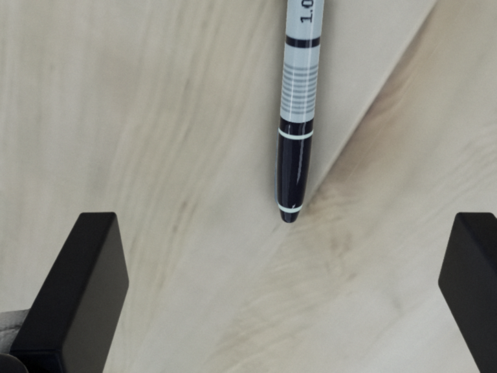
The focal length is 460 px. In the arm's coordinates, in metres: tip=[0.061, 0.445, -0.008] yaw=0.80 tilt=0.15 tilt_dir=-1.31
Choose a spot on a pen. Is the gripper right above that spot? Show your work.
Pen: pixel (303, 71)
Going straight down, the gripper lands at: (286, 97)
Offset right in the image ≈ 0.005 m
Offset up in the image ≈ 0.011 m
Image right, in the arm's axes = (cos(yaw), sin(yaw)) = (cos(0.80), sin(0.80)) = (0.697, 0.717)
Image up, in the arm's axes = (-sin(yaw), cos(yaw)) = (-0.717, 0.697)
Move = offset right * image right + offset up * image up = 0.005 * (0.697, 0.717) + 0.011 * (-0.717, 0.697) = (-0.004, 0.011) m
Goal = tip + move = (0.061, 0.445) + (-0.004, 0.011) = (0.057, 0.456) m
Distance to move = sqrt((-0.004)^2 + 0.011^2) = 0.012 m
Lined up (within 0.02 m)? 0.012 < 0.02, so yes
